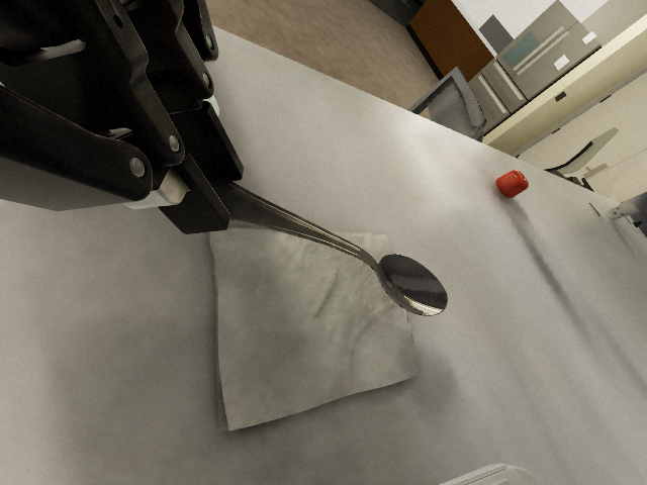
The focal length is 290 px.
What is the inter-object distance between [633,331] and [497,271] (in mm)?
622

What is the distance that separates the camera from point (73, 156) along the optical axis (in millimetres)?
58

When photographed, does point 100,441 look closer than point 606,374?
Yes

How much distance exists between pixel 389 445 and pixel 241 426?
0.376ft

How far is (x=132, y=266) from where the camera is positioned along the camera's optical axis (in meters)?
0.162

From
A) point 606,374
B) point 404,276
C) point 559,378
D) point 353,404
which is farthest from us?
point 606,374

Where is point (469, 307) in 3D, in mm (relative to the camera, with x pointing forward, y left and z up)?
(344, -173, -77)

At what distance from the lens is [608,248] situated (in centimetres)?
111.5

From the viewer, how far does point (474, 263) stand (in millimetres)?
406

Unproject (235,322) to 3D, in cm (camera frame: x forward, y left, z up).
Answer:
(17.5, 5.3, -4.8)

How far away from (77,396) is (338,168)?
0.277 m

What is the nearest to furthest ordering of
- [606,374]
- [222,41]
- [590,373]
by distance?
[222,41] < [590,373] < [606,374]

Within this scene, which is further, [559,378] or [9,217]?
[559,378]

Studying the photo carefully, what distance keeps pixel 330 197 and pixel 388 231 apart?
80 mm

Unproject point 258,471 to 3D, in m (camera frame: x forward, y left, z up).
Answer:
(0.151, 0.034, -0.119)

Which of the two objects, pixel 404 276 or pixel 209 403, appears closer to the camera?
pixel 209 403

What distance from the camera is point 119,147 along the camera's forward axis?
0.069 meters

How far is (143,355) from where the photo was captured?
0.480 ft

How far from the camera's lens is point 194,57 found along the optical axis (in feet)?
0.340

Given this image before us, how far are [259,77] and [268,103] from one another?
4.0 centimetres

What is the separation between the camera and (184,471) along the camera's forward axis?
135 millimetres

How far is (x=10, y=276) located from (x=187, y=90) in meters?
0.119

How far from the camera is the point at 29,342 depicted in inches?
4.96
